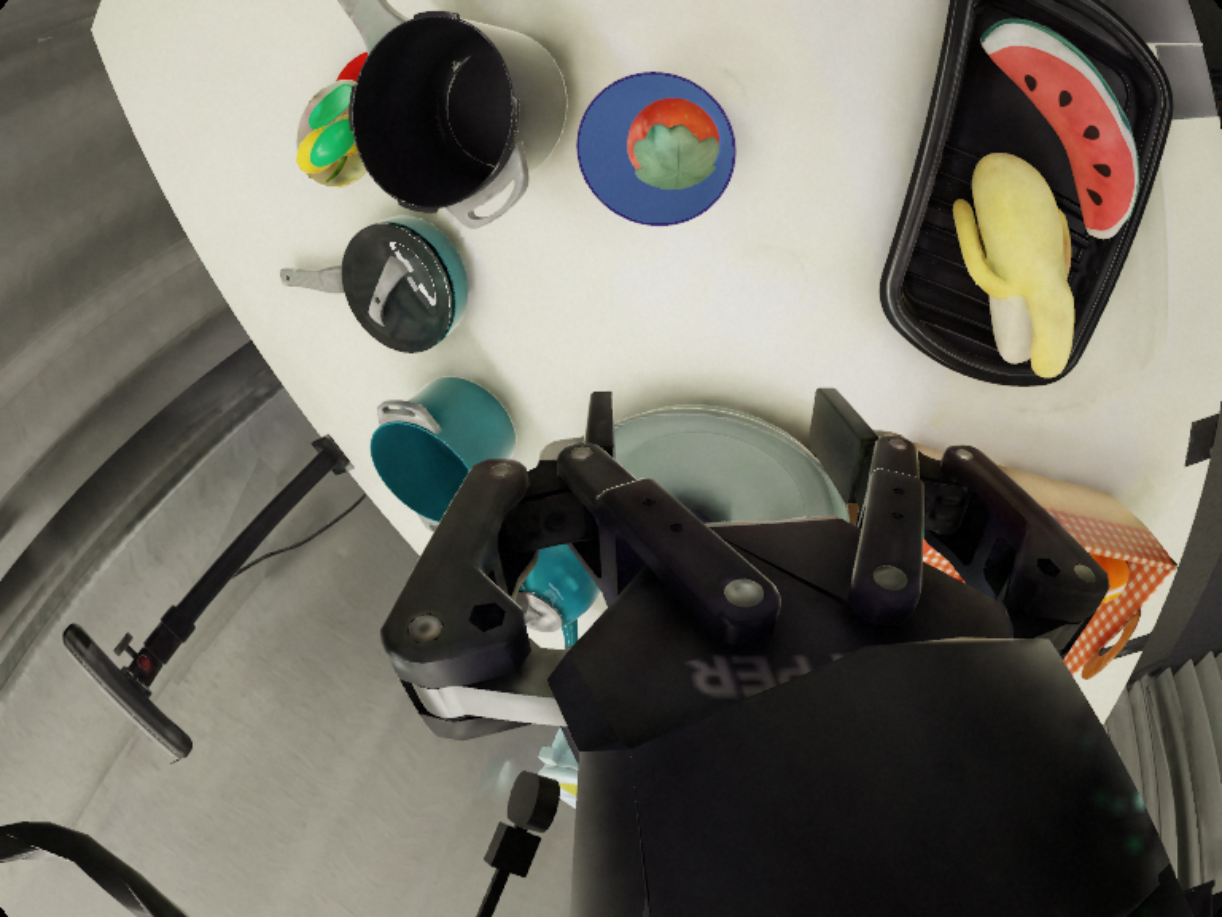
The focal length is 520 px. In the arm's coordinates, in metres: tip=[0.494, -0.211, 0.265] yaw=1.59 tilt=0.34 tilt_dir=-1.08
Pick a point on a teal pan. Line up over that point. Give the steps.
Teal pan: at (389, 288)
Where the gripper would land: (752, 250)
Offset right in the image ≈ -0.255 m
Offset up in the image ≈ -0.023 m
Image right, in the arm's axes = (cos(yaw), sin(yaw)) = (cos(1.59), sin(1.59)) = (-0.019, 1.000)
Image up, in the arm's axes = (-sin(yaw), cos(yaw)) = (-1.000, -0.019)
Move = offset right × image right + offset up × image up = -0.255 × (-0.019, 1.000) + (-0.023) × (-1.000, -0.019) = (0.028, -0.255) m
New position = tip + move = (0.494, -0.211) + (0.028, -0.255) = (0.522, -0.466) m
Distance to move = √(0.028² + (-0.255)²) = 0.257 m
Lined up before moving (within 0.02 m)? 0.257 ≥ 0.02, so no
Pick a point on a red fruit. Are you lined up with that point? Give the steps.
Red fruit: at (669, 159)
Where the gripper would land: (752, 250)
Offset right in the image ≈ -0.044 m
Offset up in the image ≈ 0.063 m
Image right, in the arm's axes = (cos(yaw), sin(yaw)) = (cos(1.59), sin(1.59)) = (-0.019, 1.000)
Image up, in the arm's axes = (-sin(yaw), cos(yaw)) = (-1.000, -0.019)
Move = offset right × image right + offset up × image up = -0.044 × (-0.019, 1.000) + 0.063 × (-1.000, -0.019) = (-0.062, -0.045) m
New position = tip + move = (0.494, -0.211) + (-0.062, -0.045) = (0.432, -0.256) m
Distance to move = √((-0.062)² + (-0.045)²) = 0.077 m
Lined up (within 0.02 m)? 0.077 ≥ 0.02, so no
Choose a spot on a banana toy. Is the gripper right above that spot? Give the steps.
Banana toy: at (1014, 247)
Where the gripper would land: (752, 250)
Offset right in the image ≈ 0.144 m
Offset up in the image ≈ 0.047 m
Image right, in the arm's axes = (cos(yaw), sin(yaw)) = (cos(1.59), sin(1.59)) = (-0.019, 1.000)
Image up, in the arm's axes = (-sin(yaw), cos(yaw)) = (-1.000, -0.019)
Move = offset right × image right + offset up × image up = 0.144 × (-0.019, 1.000) + 0.047 × (-1.000, -0.019) = (-0.050, 0.143) m
New position = tip + move = (0.494, -0.211) + (-0.050, 0.143) = (0.444, -0.068) m
Distance to move = √((-0.050)² + 0.143²) = 0.151 m
Lined up (within 0.02 m)? 0.151 ≥ 0.02, so no
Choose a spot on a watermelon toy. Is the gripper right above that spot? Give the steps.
Watermelon toy: at (1044, 81)
Where the gripper would land: (752, 250)
Offset right in the image ≈ 0.152 m
Offset up in the image ≈ 0.140 m
Image right, in the arm's axes = (cos(yaw), sin(yaw)) = (cos(1.59), sin(1.59)) = (-0.019, 1.000)
Image up, in the arm's axes = (-sin(yaw), cos(yaw)) = (-1.000, -0.019)
Move = offset right × image right + offset up × image up = 0.152 × (-0.019, 1.000) + 0.140 × (-1.000, -0.019) = (-0.143, 0.149) m
New position = tip + move = (0.494, -0.211) + (-0.143, 0.149) = (0.351, -0.062) m
Distance to move = √((-0.143)² + 0.149²) = 0.207 m
Lined up (within 0.02 m)? 0.207 ≥ 0.02, so no
